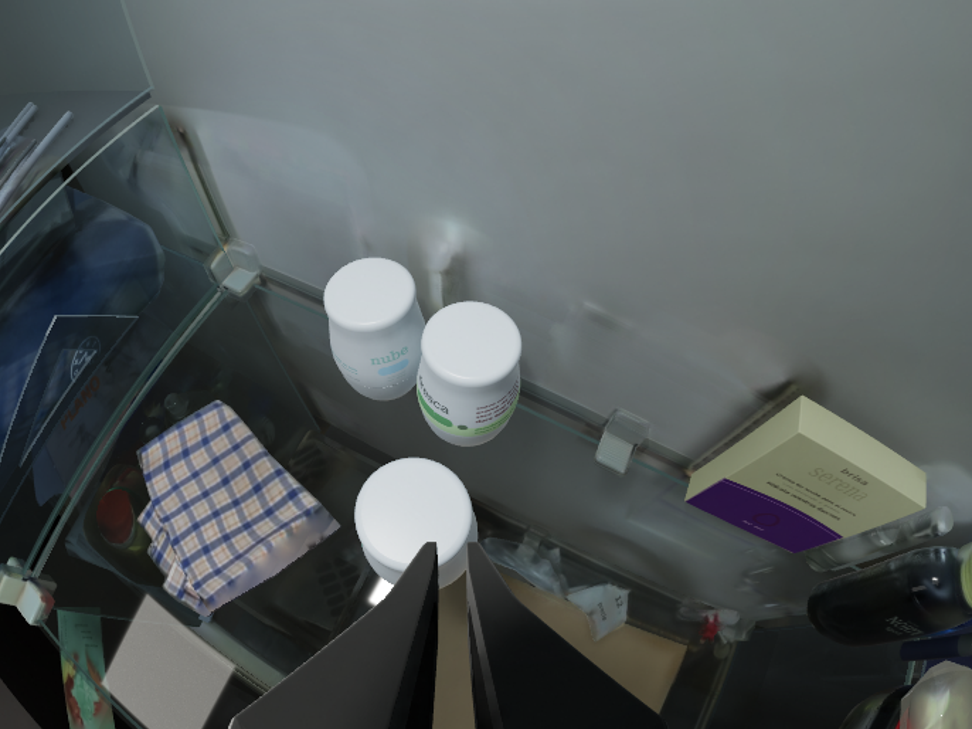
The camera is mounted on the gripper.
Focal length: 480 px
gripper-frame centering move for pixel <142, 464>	0.197 metres to the left; 0.049 metres down.
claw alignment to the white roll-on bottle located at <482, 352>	0.013 metres to the right; 0.020 metres up.
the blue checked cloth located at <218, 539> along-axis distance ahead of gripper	0.099 metres.
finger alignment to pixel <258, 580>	0.109 metres to the left; 0.097 metres down.
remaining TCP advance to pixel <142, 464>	0.125 metres.
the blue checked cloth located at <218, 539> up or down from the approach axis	Down.
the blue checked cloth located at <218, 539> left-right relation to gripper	Left.
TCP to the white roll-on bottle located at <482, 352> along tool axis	0.110 metres.
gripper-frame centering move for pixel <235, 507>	0.127 metres to the left; 0.069 metres down.
